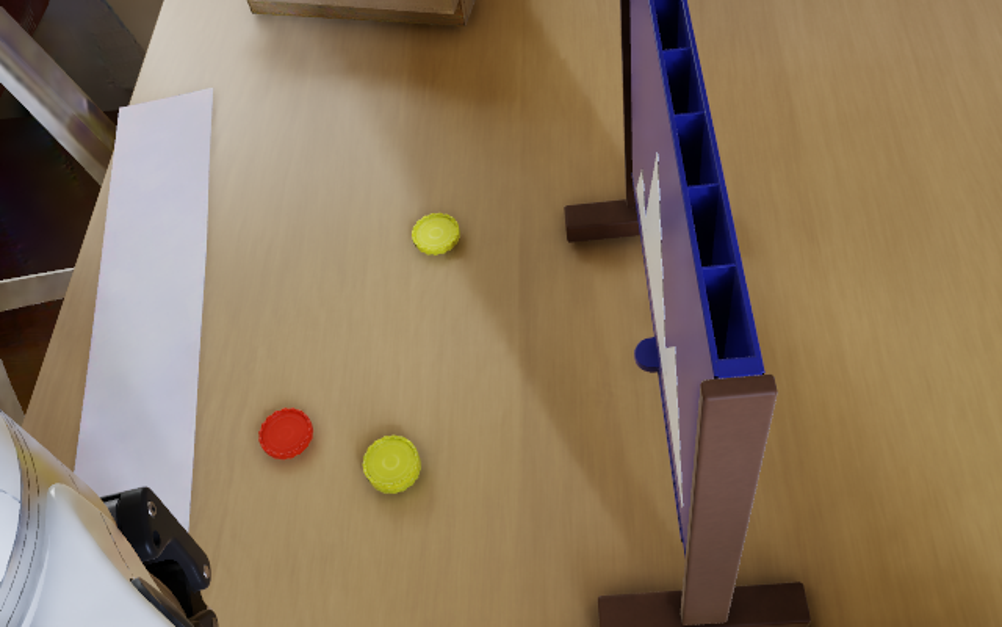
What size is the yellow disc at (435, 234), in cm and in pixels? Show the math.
Physical size ~ 3.3 cm
Edges: (412, 234), (459, 234)
Apparent size = 459 - 412 = 47 px
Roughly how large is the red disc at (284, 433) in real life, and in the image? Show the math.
Physical size ~ 3.1 cm
Edges: (261, 445), (309, 421)
Apparent size = sqrt((309 - 261)**2 + (445 - 421)**2) = 54 px
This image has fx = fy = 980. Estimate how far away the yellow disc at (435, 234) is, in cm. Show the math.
Distance from the camera = focal length * physical size / apparent size = 980 * 3.3 / 47 = 68.8 cm
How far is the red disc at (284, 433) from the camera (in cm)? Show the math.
Distance from the camera = focal length * physical size / apparent size = 980 * 3.1 / 54 = 56.3 cm
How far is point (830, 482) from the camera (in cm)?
52.7
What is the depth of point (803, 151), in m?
0.66
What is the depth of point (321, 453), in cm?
57.5
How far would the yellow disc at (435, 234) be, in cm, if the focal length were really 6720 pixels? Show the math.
Distance from the camera = focal length * physical size / apparent size = 6720 * 3.3 / 47 = 471.8 cm
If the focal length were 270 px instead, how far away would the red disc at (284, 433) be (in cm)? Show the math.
Distance from the camera = focal length * physical size / apparent size = 270 * 3.1 / 54 = 15.5 cm
